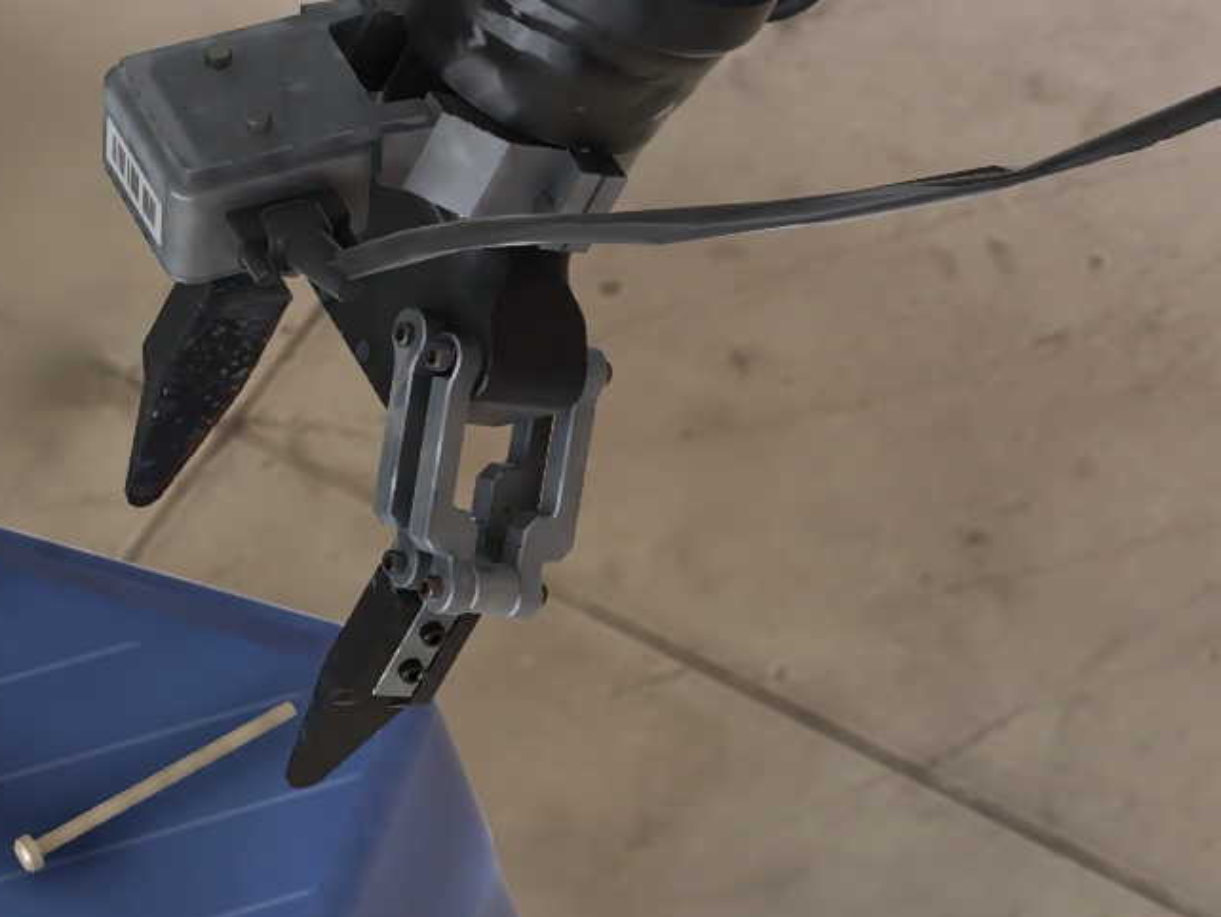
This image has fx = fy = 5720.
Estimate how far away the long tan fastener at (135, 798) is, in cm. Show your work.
True size ≈ 6.5 cm
Edges: (19, 858), (273, 728)
Size in the image = sqrt((273 - 19)^2 + (858 - 728)^2) = 285 px
Depth = focal length * true size / size in the image = 5720 * 6.5 / 285 = 130.5 cm
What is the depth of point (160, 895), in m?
1.250
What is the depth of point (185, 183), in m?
1.080
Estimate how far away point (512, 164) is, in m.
1.095
